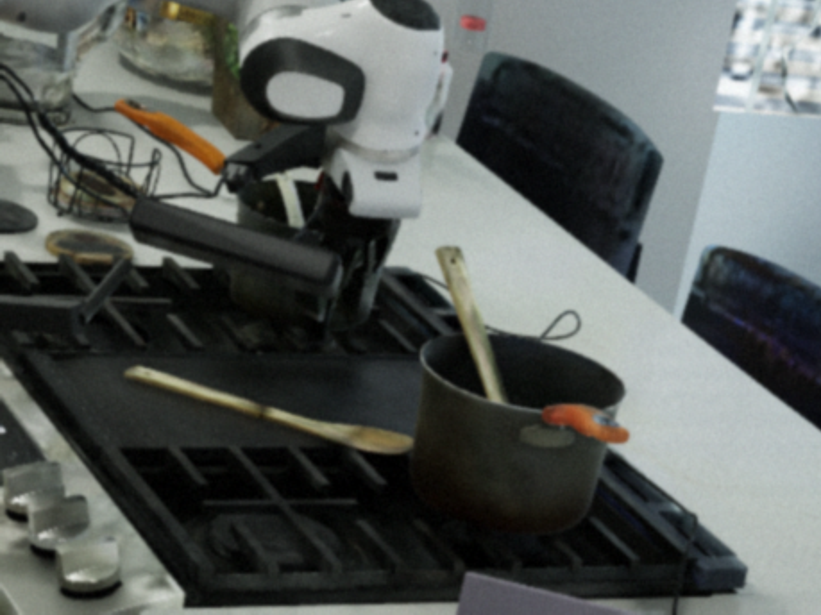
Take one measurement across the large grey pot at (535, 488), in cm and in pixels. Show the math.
Actual size ≈ 17.6 cm
Edge pixels: (415, 425), (608, 443)
Size in the image = √((608 - 415)² + (443 - 425)²) = 194 px
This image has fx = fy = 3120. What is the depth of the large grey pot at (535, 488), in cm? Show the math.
Depth = focal length · actual size / size in the image = 3120 · 17.6 / 194 = 283.1 cm
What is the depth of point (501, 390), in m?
2.894
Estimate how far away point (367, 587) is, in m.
2.692
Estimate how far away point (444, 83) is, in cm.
410.7
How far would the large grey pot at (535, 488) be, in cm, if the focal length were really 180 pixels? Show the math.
Depth = focal length · actual size / size in the image = 180 · 17.6 / 194 = 16.3 cm
